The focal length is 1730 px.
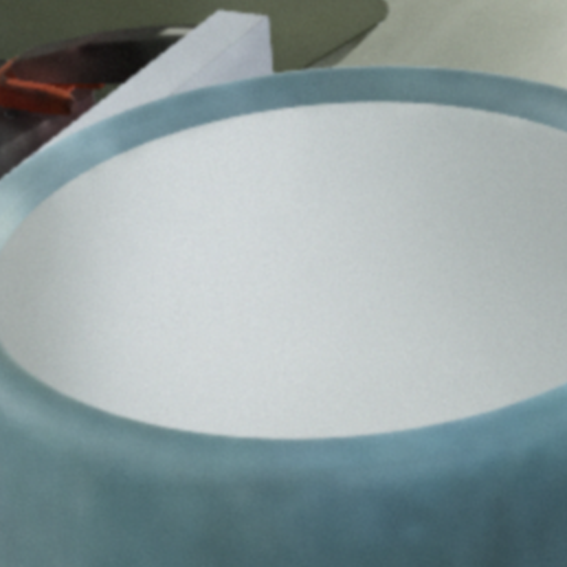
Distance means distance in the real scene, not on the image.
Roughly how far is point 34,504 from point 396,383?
81 millimetres

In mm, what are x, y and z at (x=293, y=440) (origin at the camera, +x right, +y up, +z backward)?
(1, -13, -146)

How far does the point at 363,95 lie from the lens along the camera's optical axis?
20.8cm

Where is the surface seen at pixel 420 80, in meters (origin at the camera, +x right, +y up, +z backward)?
(0.016, 0.024, -0.207)

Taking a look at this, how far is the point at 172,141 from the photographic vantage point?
0.21 metres

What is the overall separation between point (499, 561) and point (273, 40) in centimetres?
62.6

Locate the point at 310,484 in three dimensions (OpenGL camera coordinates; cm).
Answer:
(0.2, -1.7, -14.3)

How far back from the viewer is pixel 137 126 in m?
0.20

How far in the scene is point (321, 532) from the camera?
0.14 meters

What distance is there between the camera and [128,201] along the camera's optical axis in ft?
0.68

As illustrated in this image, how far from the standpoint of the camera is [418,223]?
216mm

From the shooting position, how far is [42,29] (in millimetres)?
792

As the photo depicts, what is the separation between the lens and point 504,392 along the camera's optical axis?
0.22 meters

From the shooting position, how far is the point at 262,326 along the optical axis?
22.4cm
